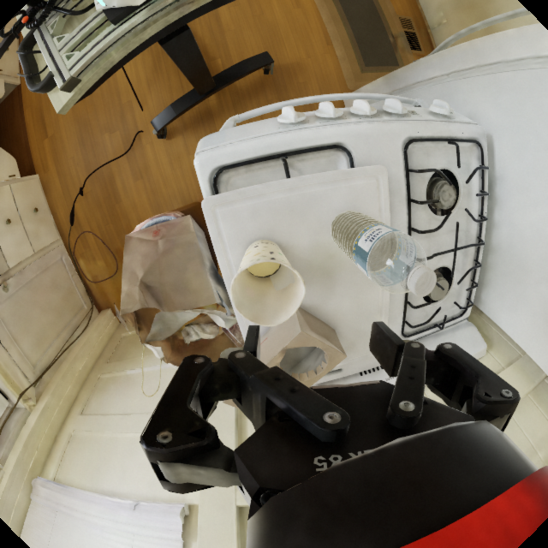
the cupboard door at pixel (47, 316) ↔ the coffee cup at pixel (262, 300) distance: 139.3 cm
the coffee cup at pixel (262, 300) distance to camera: 34.9 cm
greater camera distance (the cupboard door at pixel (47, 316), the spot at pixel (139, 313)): the cupboard door at pixel (47, 316)
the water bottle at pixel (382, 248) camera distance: 23.1 cm
